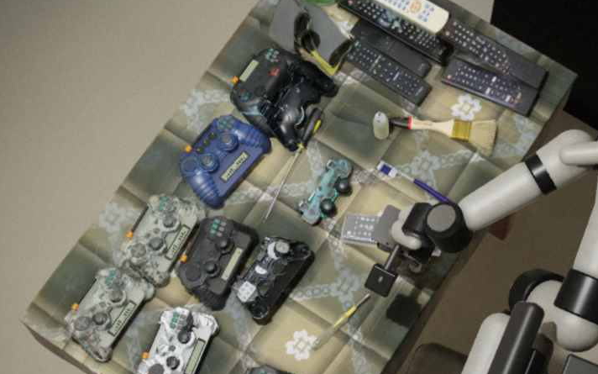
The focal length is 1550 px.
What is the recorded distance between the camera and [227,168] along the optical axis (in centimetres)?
270.3

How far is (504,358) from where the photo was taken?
7.211 feet

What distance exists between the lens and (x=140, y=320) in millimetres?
2654

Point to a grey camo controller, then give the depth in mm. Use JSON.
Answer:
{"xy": [154, 234], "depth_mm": 2659}

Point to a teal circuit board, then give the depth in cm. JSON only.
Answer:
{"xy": [327, 206], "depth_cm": 267.2}

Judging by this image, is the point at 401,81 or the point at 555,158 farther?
the point at 401,81

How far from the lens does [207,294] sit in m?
2.63

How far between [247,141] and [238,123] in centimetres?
3.6

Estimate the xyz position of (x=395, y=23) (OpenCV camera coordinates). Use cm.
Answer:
(17.4, -29.6, 279.2)

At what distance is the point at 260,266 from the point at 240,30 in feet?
1.49

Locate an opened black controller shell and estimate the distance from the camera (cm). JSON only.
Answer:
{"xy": [244, 287], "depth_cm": 265.4}

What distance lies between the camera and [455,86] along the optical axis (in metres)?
2.75

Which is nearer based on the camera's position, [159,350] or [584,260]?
[584,260]

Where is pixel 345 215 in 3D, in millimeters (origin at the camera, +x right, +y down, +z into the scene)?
(81, 50, 2700)

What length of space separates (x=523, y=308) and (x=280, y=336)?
1.811 ft

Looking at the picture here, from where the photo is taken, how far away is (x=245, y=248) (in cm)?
264.8

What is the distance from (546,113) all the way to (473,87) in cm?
13.8

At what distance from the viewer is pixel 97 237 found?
8.879 ft

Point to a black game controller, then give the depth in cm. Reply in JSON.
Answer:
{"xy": [213, 235], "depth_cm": 265.5}

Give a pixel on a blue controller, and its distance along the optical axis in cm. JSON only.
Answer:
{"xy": [207, 158], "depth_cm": 268.9}

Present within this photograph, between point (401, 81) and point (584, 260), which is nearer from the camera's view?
point (584, 260)

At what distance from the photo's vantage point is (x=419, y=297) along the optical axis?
264.7cm
